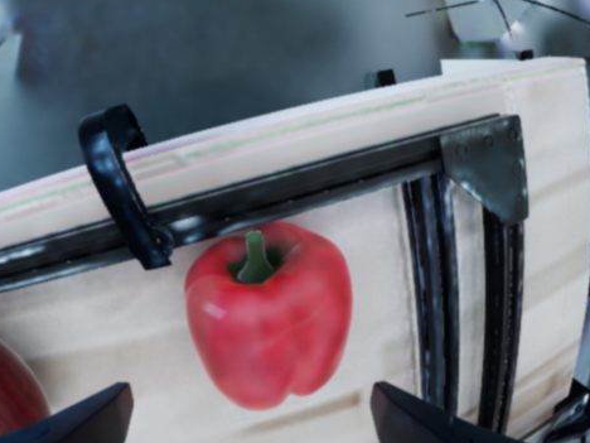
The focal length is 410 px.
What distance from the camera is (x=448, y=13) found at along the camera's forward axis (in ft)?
3.461

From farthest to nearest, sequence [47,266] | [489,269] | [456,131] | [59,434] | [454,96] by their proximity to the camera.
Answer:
[489,269], [454,96], [456,131], [47,266], [59,434]

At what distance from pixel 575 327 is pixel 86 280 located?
40.2 centimetres

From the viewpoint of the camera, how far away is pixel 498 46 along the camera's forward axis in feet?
3.676

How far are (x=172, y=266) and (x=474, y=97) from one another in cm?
20.2

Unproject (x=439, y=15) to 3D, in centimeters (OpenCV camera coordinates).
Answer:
(44.3, -59.5, 105.1)

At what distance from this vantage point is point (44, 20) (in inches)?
31.82

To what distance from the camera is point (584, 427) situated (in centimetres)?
30.9

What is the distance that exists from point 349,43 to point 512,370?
3.109 feet

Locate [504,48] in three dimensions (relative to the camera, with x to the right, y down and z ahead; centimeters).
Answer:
(70.0, -54.2, 112.8)

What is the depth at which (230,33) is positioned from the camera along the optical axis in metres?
0.938

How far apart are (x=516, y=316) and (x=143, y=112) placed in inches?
36.67

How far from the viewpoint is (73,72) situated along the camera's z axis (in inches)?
34.14

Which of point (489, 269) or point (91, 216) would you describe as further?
point (489, 269)

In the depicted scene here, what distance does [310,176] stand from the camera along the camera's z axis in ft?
0.630

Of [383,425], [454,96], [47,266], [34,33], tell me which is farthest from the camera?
[34,33]

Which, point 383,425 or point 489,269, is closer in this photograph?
point 383,425

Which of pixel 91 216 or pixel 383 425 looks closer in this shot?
pixel 383 425

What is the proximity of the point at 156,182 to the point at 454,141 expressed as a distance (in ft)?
0.509

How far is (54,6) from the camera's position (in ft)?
2.642

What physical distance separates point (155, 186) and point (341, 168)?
3.63 inches

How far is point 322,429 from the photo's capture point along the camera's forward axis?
26.5 centimetres

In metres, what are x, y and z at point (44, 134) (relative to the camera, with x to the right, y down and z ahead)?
(-0.639, -0.218, 0.888)
